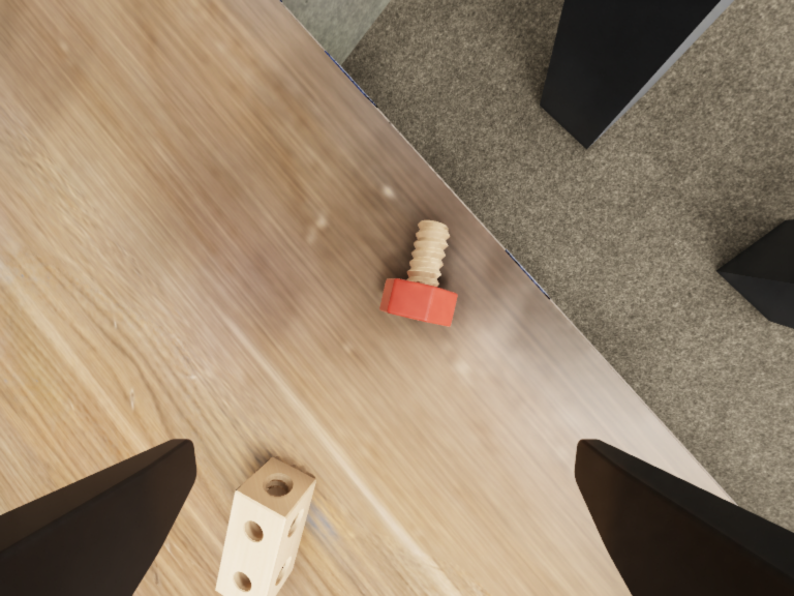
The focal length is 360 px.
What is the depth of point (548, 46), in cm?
75.1
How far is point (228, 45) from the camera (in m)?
0.150
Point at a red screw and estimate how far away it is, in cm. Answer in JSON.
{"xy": [421, 289], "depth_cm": 11.8}
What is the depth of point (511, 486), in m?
0.145
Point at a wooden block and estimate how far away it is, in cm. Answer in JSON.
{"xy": [274, 509], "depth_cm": 15.1}
